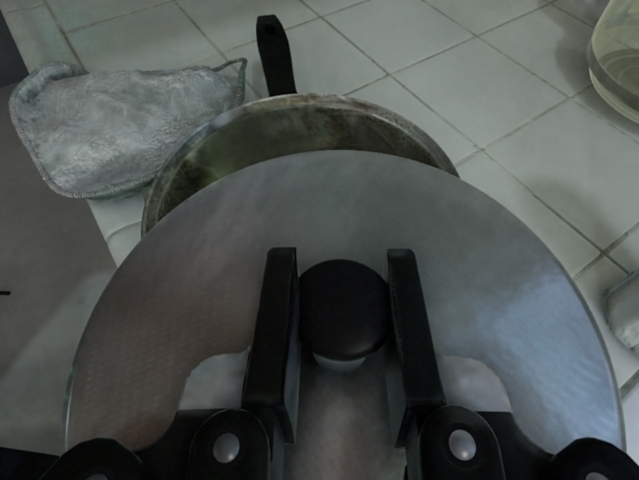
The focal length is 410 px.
Answer this for the image: the spot at [136, 361] closer to the camera than the spot at [606, 460]? Return JSON. -> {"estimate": false}
From the camera, how far is the grey cloth seen at [119, 125], in m? Return JSON. -> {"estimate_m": 0.299}
Compute the norm of the vector from the grey cloth seen at [119, 125] to the spot at [136, 361]. I need it in m. Return JSON. -> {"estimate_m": 0.236}
From the camera's point of view, is the spot at [120, 21] more than 0.2 m away? Return JSON. -> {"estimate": true}
Give the 3D distance separating the spot at [559, 245] and the spot at [120, 21]. I need it in m. Return JSON. -> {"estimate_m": 0.442}
How far is it from the spot at [397, 58] over to the spot at [606, 460], in m? Return JSON. -> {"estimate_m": 0.372}
What is the true 3D distance from the spot at [138, 319] to the spot at [458, 53], in m? Return JSON. -> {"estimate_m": 0.371}
